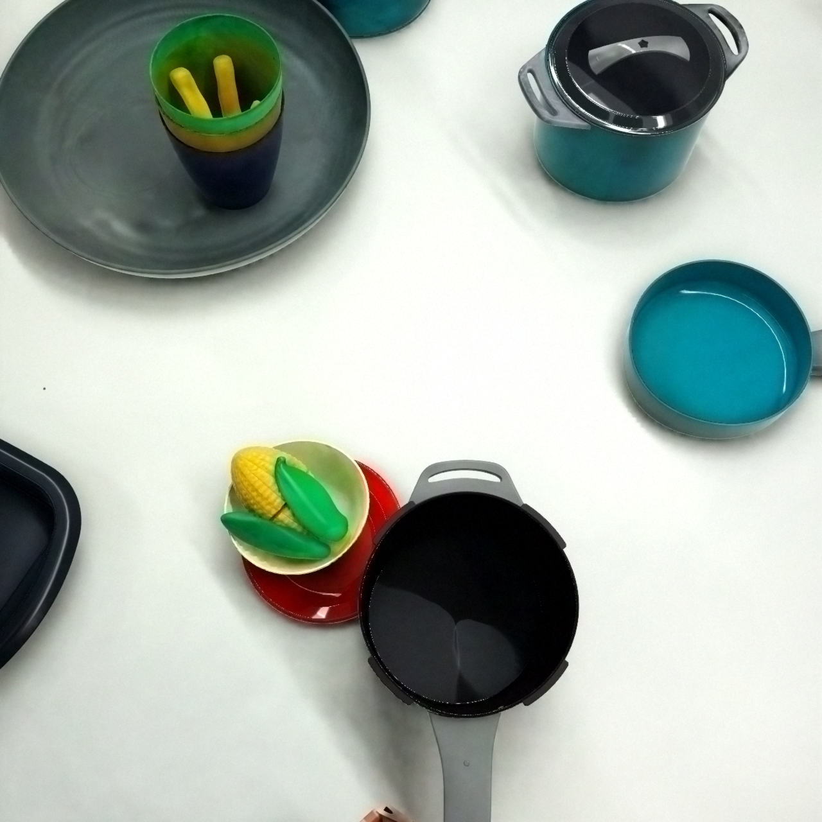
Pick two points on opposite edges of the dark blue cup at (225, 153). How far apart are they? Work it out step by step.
Real span: about 6.2 cm
Opposite edges: (181, 162), (280, 144)
Apparent span = sqrt((280 - 181)^2 + (162 - 144)^2) = 101 px
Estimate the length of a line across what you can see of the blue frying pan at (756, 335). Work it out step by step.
Real span: about 12.2 cm
Opposite edges: (649, 416), (780, 285)
Apparent span = sqrt((780 - 649)^2 + (416 - 285)^2) = 185 px
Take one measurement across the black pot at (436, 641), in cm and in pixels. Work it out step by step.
Real span: about 11.6 cm
Opposite edges: (359, 587), (554, 684)
Apparent span = sqrt((554 - 359)^2 + (684 - 587)^2) = 218 px
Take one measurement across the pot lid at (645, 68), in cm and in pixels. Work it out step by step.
Real span: about 11.1 cm
Opposite edges: (548, 68), (726, 68)
Apparent span = 726 - 548 = 178 px
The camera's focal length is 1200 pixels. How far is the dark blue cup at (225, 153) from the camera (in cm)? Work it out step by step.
Depth = focal length * real span / apparent span = 1200 * 6.2 / 101 = 73.7 cm
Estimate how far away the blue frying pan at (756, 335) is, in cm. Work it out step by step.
Depth = focal length * real span / apparent span = 1200 * 12.2 / 185 = 79.1 cm
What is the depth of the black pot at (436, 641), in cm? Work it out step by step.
Depth = focal length * real span / apparent span = 1200 * 11.6 / 218 = 63.9 cm
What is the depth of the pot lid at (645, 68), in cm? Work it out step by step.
Depth = focal length * real span / apparent span = 1200 * 11.1 / 178 = 74.8 cm
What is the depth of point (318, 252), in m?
0.793
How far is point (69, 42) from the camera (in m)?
0.841
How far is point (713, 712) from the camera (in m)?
0.680
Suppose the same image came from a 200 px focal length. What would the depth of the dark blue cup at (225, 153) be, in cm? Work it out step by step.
Depth = focal length * real span / apparent span = 200 * 6.2 / 101 = 12.3 cm
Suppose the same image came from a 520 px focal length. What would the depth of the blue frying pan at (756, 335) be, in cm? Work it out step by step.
Depth = focal length * real span / apparent span = 520 * 12.2 / 185 = 34.3 cm
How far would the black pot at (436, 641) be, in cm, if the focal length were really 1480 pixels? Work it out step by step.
Depth = focal length * real span / apparent span = 1480 * 11.6 / 218 = 78.8 cm
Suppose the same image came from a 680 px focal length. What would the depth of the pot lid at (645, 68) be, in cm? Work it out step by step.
Depth = focal length * real span / apparent span = 680 * 11.1 / 178 = 42.4 cm
